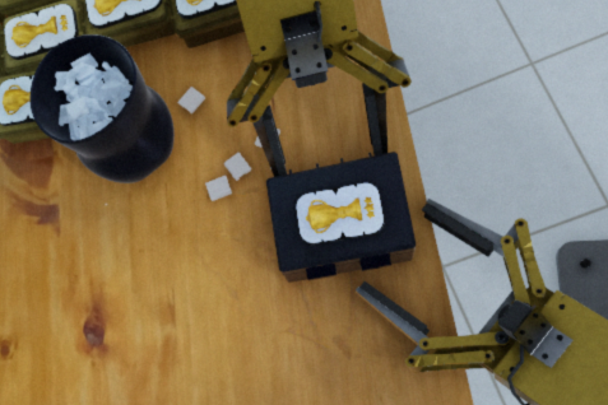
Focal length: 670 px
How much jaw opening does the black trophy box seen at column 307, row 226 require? about 0.119 metres
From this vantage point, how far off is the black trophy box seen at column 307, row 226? about 0.591 metres
